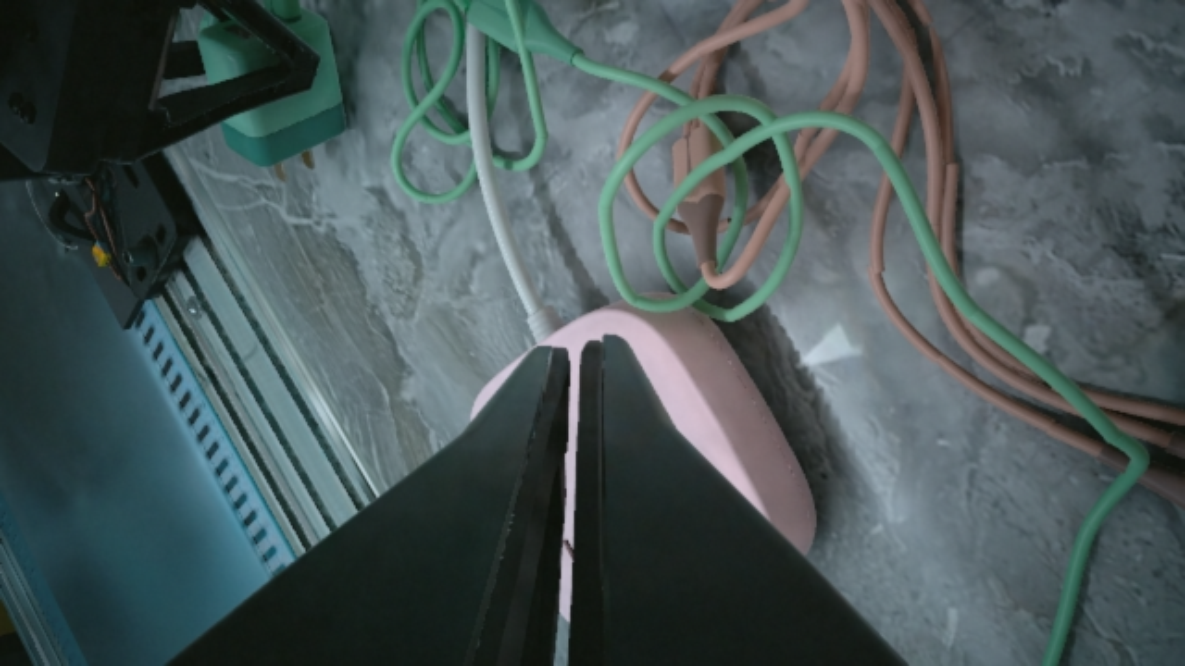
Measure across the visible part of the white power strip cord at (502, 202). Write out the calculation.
Physical size ≈ 8.7 cm
Edges: (466, 38), (526, 310)
Size in the image = √((526 - 466)² + (310 - 38)²) = 279 px
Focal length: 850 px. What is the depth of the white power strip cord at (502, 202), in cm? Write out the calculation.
Depth = focal length · physical size / size in the image = 850 · 8.7 / 279 = 26.5 cm
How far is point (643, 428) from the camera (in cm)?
8.1
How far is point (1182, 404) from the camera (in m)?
0.19
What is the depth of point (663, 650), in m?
0.05
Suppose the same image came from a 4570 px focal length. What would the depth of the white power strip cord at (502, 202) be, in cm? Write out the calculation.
Depth = focal length · physical size / size in the image = 4570 · 8.7 / 279 = 142.5 cm
